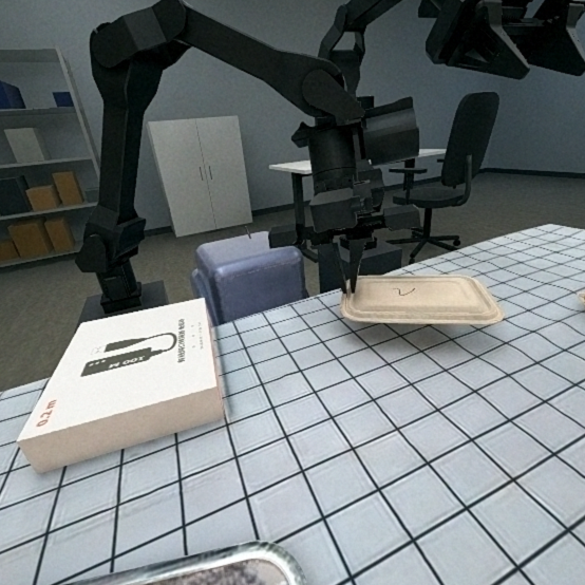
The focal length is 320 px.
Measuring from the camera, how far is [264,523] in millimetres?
241

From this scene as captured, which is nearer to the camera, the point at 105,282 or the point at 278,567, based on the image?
the point at 278,567

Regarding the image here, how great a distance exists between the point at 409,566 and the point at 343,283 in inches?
11.12

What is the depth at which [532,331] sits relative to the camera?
0.406m

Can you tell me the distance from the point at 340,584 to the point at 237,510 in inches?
3.36

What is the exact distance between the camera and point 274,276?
0.671m

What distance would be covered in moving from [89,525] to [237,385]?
16.5 cm

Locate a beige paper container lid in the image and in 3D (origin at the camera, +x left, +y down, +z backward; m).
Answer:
(476, 303), at (-0.211, 0.012, -0.371)

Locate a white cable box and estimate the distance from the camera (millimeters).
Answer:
[175,370], 337 millimeters

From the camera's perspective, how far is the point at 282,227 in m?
0.415

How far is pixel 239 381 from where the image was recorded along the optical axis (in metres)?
0.376

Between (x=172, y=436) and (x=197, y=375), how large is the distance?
0.197 ft

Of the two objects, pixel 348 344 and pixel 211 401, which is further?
pixel 348 344

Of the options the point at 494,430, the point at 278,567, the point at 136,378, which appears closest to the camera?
the point at 278,567

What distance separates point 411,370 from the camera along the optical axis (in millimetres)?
367

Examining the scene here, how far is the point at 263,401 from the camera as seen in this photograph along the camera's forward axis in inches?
13.60

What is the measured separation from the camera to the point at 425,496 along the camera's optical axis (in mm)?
246

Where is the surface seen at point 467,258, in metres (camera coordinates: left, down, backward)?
(-0.343, -0.068, -0.632)

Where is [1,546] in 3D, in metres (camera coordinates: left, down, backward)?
(0.211, 0.184, -0.243)
